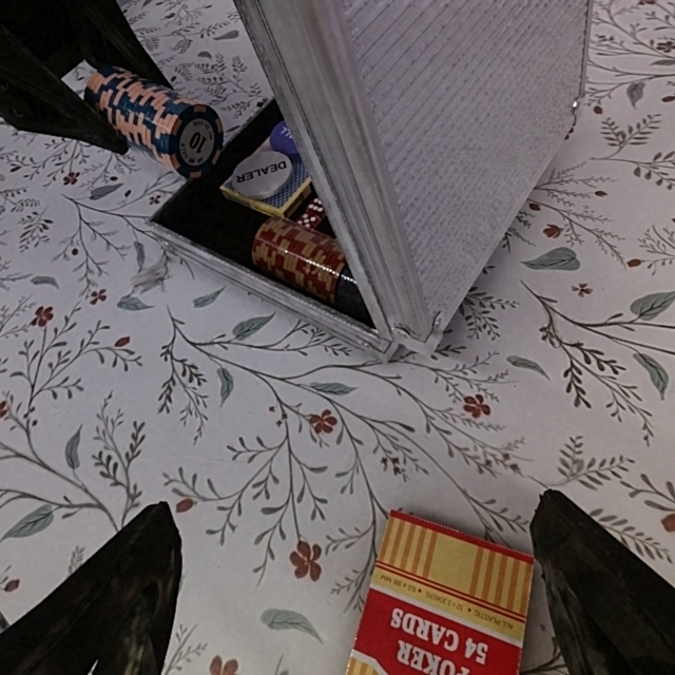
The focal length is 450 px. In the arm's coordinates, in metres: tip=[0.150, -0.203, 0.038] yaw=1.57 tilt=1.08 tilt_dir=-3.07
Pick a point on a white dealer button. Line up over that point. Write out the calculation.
White dealer button: at (258, 185)
Where the gripper would land: (395, 562)
Error right in the picture ≈ -0.082 m
Error up in the picture ≈ 0.252 m
Picture right, in the arm's axes = (cos(yaw), sin(yaw)) = (cos(1.57), sin(1.57)) = (0.001, 1.000)
Picture up, in the arm's axes = (-sin(yaw), cos(yaw)) = (-1.000, 0.001)
Move = error right × picture right + error up × picture up = -0.082 × (0.001, 1.000) + 0.252 × (-1.000, 0.001) = (-0.252, -0.082) m
Goal = tip + move = (0.150, -0.203) + (-0.252, -0.082) = (-0.102, -0.285) m
Distance to move = √((-0.252)² + (-0.082)²) = 0.265 m
Lined up already (within 0.02 m)? 0.265 ≥ 0.02, so no
